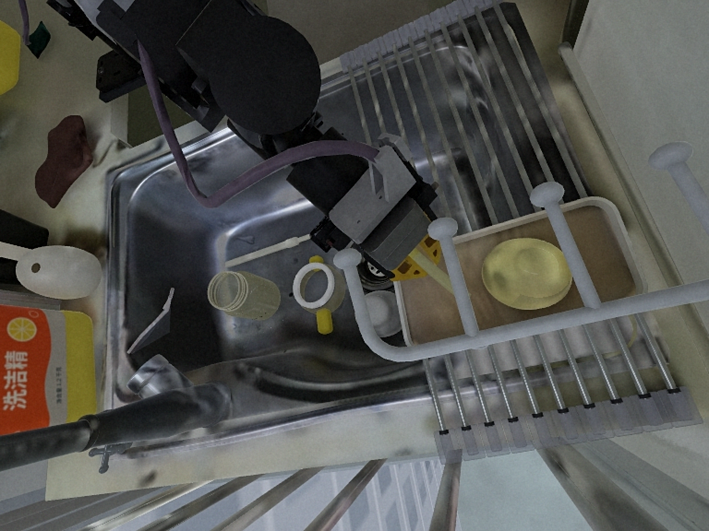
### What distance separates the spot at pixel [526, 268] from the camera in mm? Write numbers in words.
Two hundred sixty-six millimetres

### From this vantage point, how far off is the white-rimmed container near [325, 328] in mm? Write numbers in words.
Five hundred sixty-seven millimetres

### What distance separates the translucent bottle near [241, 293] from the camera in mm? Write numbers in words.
Five hundred twenty-nine millimetres

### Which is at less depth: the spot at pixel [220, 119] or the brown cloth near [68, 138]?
The spot at pixel [220, 119]

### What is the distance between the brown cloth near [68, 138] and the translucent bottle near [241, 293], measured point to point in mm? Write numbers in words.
Three hundred ninety-five millimetres

